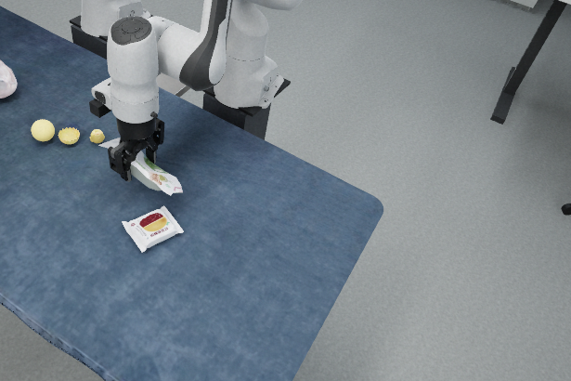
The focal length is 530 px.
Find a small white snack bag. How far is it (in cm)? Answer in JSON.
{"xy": [159, 222], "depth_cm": 109.1}
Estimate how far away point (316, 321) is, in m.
1.007
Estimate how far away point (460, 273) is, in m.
2.109
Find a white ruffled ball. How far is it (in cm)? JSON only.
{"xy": [0, 76], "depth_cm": 126.5}
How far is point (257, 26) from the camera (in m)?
1.286
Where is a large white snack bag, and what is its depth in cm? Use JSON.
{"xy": [154, 176], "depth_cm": 106.7}
